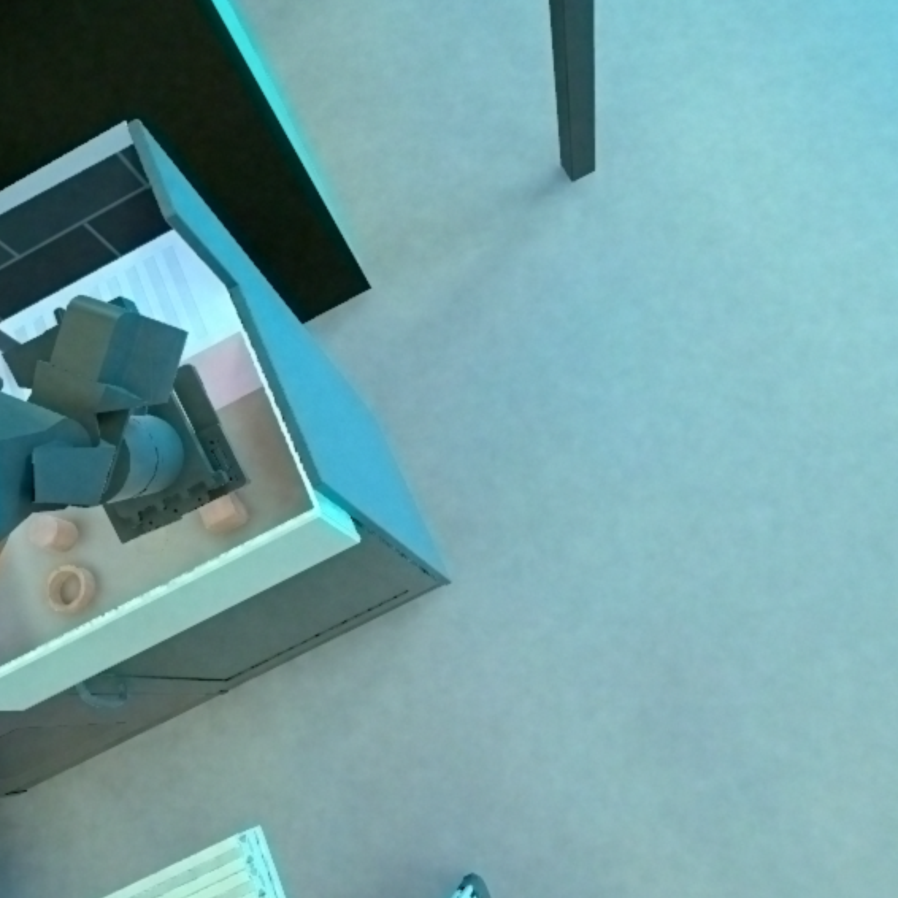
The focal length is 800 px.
The real width of the wooden ring is roughly 4.3 cm.
The real-world distance between the short cylinder @ (57, 535) and the wooden ring @ (49, 594) is approximately 5.2 cm.
